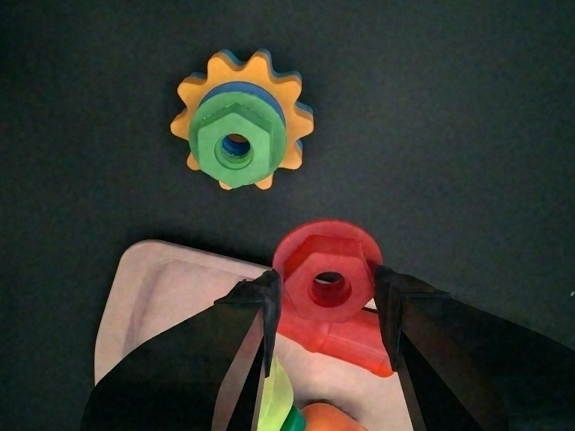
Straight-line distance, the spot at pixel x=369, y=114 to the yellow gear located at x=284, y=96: 1.6 inches.
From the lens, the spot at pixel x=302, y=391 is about 10.9 inches away.
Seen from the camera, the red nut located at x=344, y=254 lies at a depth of 5.4 inches.
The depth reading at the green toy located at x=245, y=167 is 6.4 inches.
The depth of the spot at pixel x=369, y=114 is 7.9 inches.
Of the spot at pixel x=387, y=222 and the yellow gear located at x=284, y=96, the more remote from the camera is the spot at pixel x=387, y=222.
